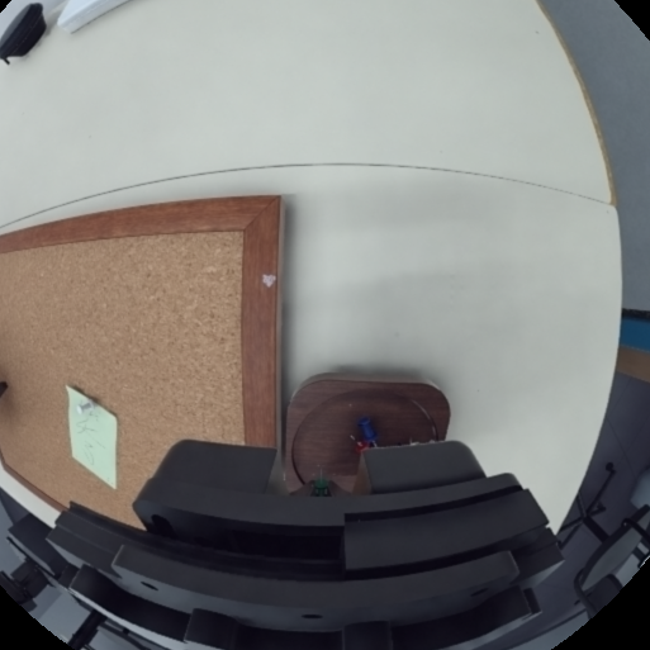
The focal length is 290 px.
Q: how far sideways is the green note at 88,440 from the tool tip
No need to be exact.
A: Left 18 centimeters
